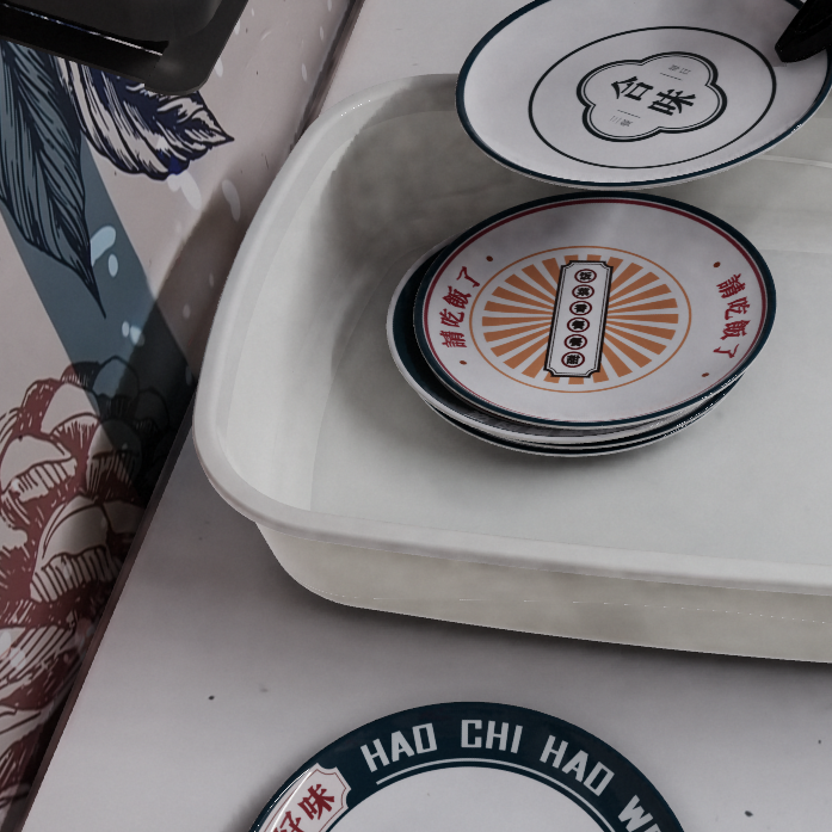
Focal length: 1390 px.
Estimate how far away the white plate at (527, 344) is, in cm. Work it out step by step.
Actual span ≈ 17.9 cm
Edges: (414, 310), (776, 310)
Apparent span = 776 - 414 = 362 px
Distance from the camera = focal length * actual span / apparent span = 1390 * 17.9 / 362 = 68.7 cm
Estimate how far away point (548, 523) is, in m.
0.650
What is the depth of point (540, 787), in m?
0.556
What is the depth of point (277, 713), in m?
0.595
